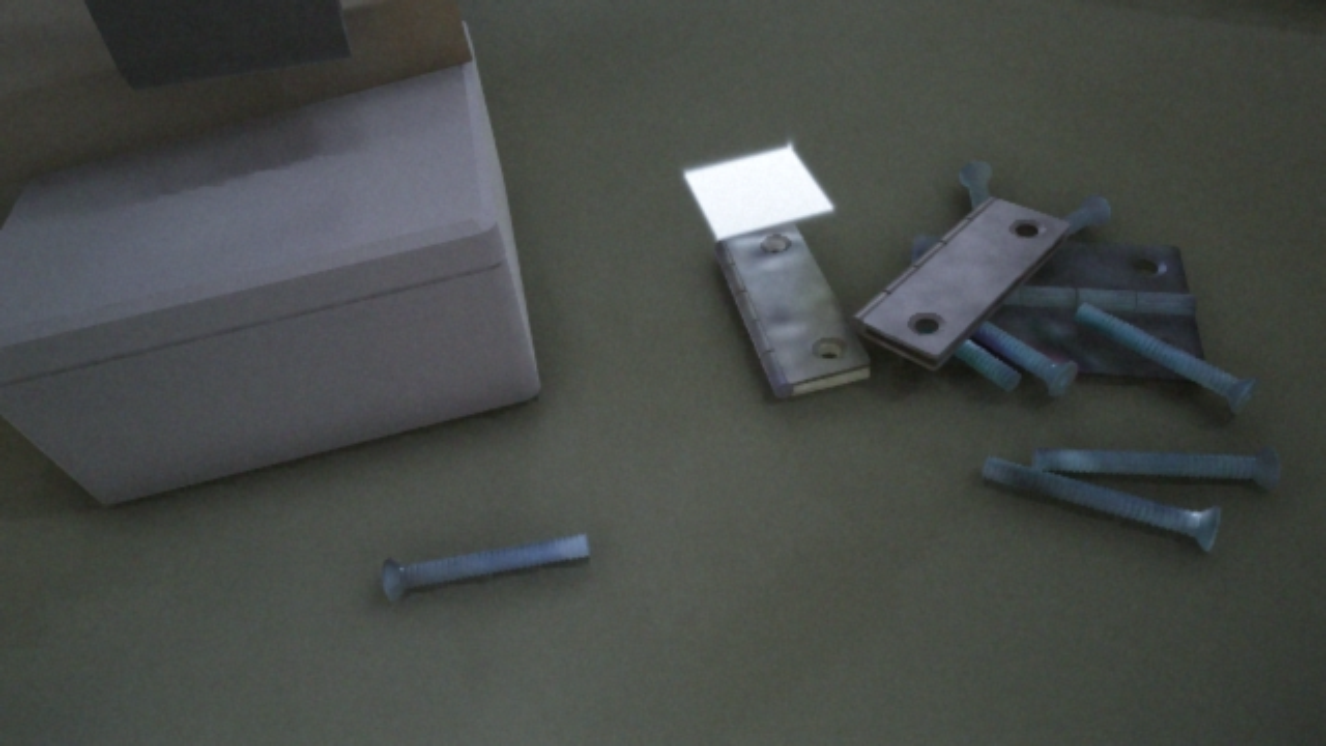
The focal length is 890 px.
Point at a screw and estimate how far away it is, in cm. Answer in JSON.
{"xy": [1264, 471], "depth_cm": 13.6}
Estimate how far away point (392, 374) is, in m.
0.158
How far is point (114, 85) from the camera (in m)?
0.163
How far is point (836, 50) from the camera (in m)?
0.257
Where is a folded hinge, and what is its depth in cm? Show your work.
Pixel: (763, 293)
Edges: (748, 328), (832, 292)
Size in the image = √((832 − 748)² + (328 − 292)²) = 91 px
True size ≈ 1.8 cm
Depth = focal length × true size ÷ size in the image = 890 × 1.8 ÷ 91 = 17.6 cm
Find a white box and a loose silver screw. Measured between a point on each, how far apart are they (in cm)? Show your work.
White box: pixel (123, 291), depth ≈ 13.9 cm
Loose silver screw: pixel (558, 550), depth ≈ 14.2 cm
Difference across the image ≈ 7.9 cm
Depth difference = 14.2 − 13.9 = 0.3 cm
Distance = √(difference across the image² + depth difference²) = √(7.9² + 0.3²) = 7.9 cm
